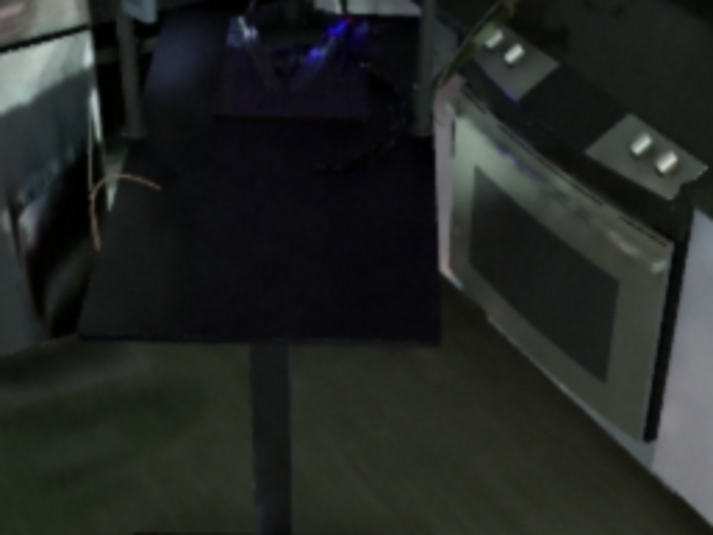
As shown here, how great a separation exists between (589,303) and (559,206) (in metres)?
0.216

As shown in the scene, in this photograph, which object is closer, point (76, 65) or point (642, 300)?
point (642, 300)

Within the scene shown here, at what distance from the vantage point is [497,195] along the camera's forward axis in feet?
11.080

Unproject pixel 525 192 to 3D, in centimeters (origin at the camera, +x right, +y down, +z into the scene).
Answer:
(36.7, -16.3, 326.5)

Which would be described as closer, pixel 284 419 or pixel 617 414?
pixel 284 419

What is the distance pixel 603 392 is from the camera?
127.84 inches

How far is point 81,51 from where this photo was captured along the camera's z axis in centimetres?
334.6

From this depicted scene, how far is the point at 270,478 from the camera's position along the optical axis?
9.850 ft

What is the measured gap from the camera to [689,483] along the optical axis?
3170 mm

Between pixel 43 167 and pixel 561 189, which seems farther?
pixel 43 167

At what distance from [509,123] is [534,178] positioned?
171 millimetres

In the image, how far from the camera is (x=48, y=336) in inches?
145.36

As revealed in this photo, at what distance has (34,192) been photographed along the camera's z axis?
11.355ft

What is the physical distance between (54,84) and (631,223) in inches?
51.20

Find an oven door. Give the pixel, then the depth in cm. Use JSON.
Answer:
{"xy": [567, 295], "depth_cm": 323.9}

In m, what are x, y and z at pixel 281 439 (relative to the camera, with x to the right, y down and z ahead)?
(-0.145, 0.334, 2.941)

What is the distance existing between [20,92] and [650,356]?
1464 millimetres

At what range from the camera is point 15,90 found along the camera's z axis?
3301 millimetres
